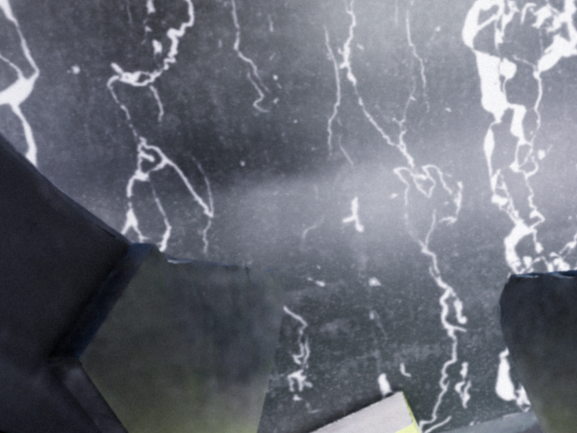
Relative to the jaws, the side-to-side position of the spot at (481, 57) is 5 centimeters to the right.
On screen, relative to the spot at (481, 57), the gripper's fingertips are lower.
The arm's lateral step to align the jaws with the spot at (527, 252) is 8 centimeters to the right.
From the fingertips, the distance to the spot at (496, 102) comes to 12 centimeters.
